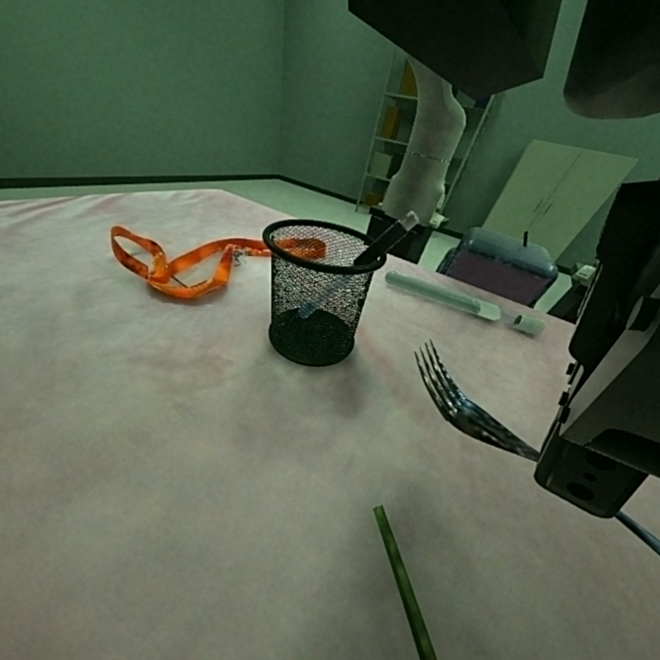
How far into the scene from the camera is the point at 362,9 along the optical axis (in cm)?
5.9

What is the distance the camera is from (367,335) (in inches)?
10.00

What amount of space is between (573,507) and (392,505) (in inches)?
4.90

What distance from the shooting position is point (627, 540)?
5.80 inches

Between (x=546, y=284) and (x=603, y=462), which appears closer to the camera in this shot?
(x=603, y=462)

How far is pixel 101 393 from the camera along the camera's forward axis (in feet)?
0.506

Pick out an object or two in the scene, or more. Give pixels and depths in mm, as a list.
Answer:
- fork (478, 419): 119 mm
- orange lanyard (194, 268): 290 mm
- black mesh holder (306, 357): 200 mm
- slender cylinder (479, 306): 321 mm

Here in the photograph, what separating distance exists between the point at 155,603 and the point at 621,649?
0.209 metres

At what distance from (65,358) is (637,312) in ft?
0.886

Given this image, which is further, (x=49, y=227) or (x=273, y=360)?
(x=49, y=227)

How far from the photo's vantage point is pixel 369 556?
0.388 feet

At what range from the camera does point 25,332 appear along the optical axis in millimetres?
178

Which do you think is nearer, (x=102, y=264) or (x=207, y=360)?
(x=207, y=360)

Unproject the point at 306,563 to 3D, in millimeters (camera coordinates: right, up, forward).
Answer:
(-11, -111, 112)

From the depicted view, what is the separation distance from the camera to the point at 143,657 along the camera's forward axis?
85 mm

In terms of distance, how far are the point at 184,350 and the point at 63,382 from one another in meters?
0.072

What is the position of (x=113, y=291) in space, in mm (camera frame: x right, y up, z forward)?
(-214, 37, 232)

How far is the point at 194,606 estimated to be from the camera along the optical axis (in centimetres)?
9.6
